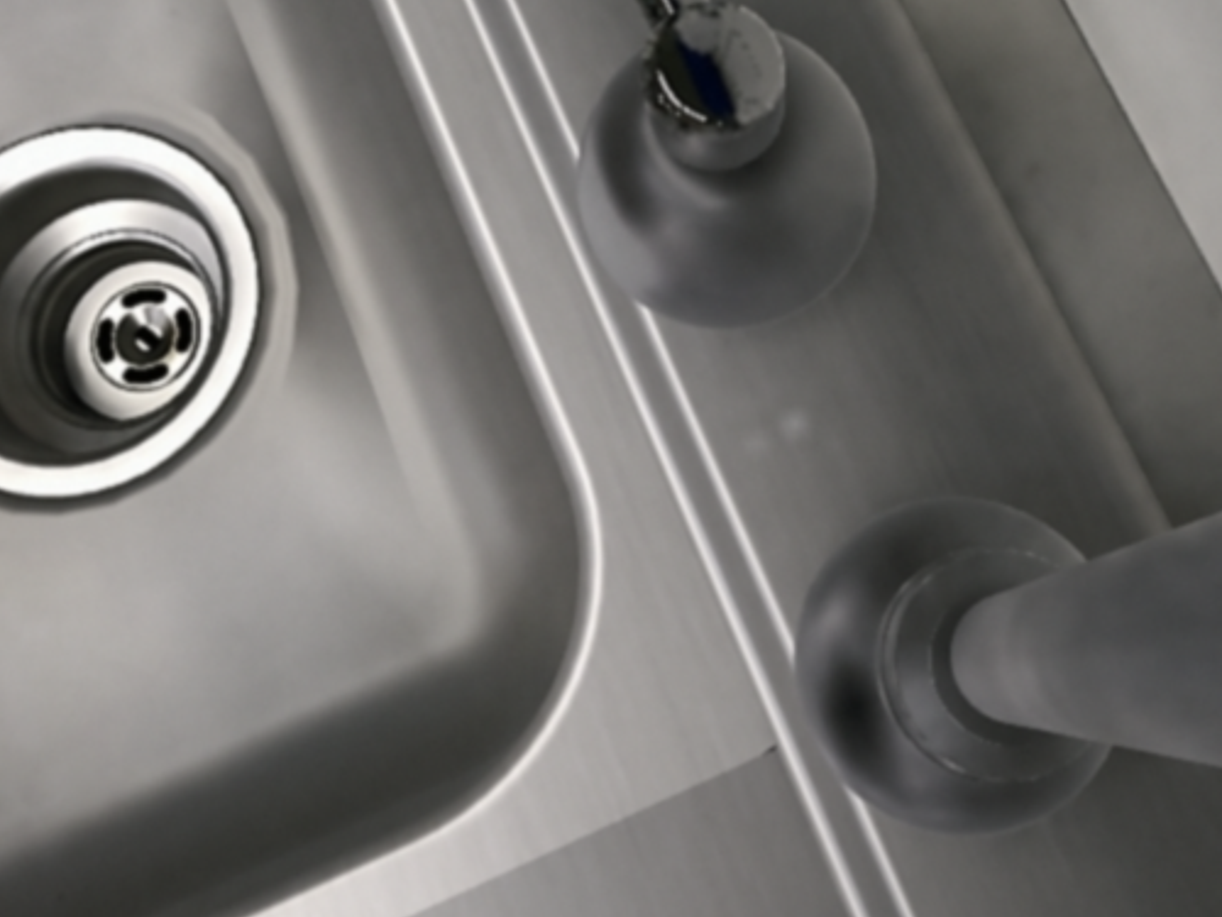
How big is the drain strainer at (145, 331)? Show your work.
Actual size ≈ 3.7 cm
Edge pixels: (145, 281), (145, 391)
Size in the image = 391 - 281 = 110 px
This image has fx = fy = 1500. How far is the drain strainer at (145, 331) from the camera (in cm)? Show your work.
Depth = focal length × actual size / size in the image = 1500 × 3.7 / 110 = 50.5 cm
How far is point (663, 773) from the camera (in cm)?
28.2
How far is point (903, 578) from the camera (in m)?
0.245
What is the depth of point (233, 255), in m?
0.451
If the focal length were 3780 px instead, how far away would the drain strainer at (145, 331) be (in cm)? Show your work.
Depth = focal length × actual size / size in the image = 3780 × 3.7 / 110 = 127.1 cm
